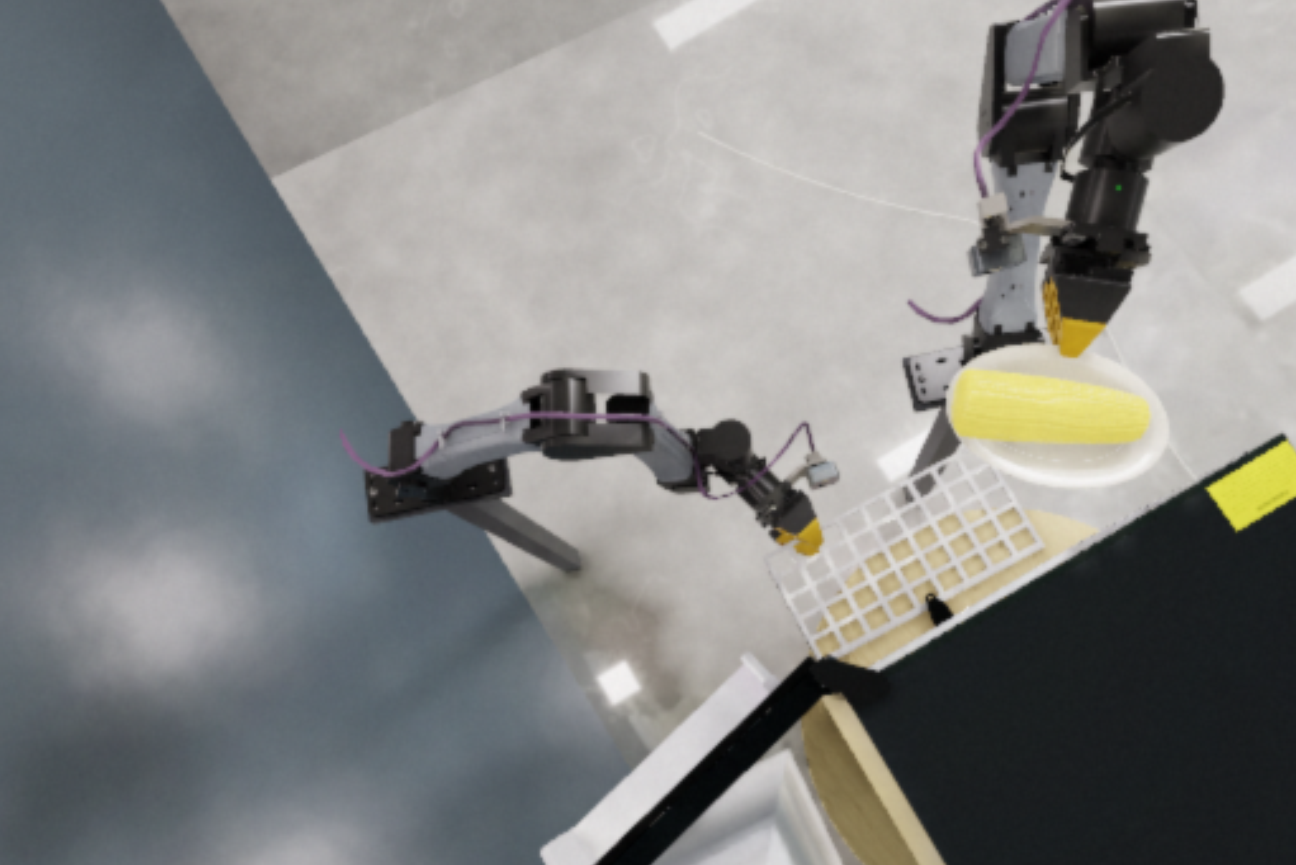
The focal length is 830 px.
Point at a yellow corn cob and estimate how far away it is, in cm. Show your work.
Position in the image: (1030, 407)
Edge pixels: (951, 401), (1148, 423)
Size in pixels = sqrt((1148 - 951)^2 + (423 - 401)^2) = 198 px
Physical size ≈ 15.8 cm
Depth = focal length * physical size / size in pixels = 830 * 15.8 / 198 = 66.2 cm
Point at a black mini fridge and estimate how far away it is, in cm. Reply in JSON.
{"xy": [1211, 741], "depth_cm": 62.8}
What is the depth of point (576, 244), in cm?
204.5
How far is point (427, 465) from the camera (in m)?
1.031
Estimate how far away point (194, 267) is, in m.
2.103
